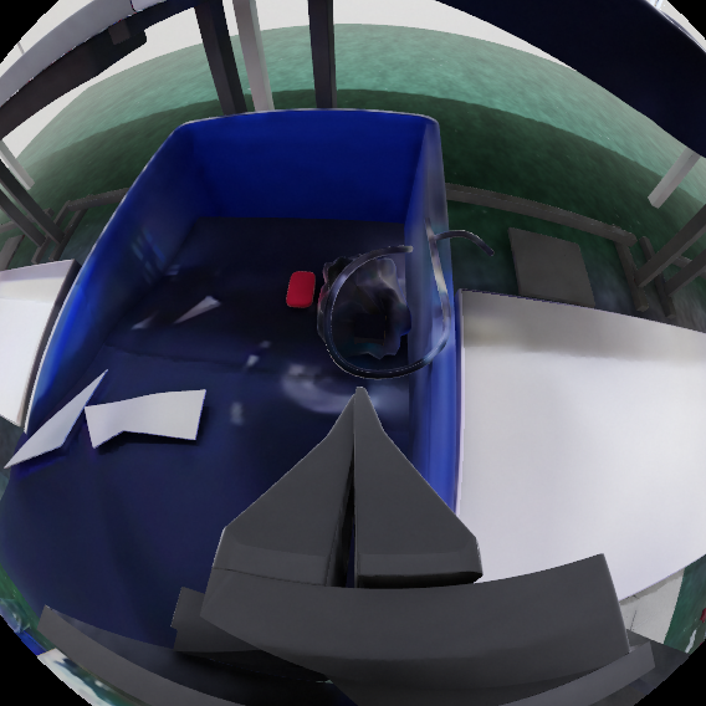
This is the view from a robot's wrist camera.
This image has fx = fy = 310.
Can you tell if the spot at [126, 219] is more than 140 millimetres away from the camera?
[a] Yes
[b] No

a

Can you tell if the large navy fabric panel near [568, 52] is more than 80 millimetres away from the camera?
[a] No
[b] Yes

b

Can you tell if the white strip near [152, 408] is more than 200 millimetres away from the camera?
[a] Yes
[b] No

a

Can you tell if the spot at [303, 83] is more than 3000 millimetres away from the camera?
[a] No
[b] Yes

a

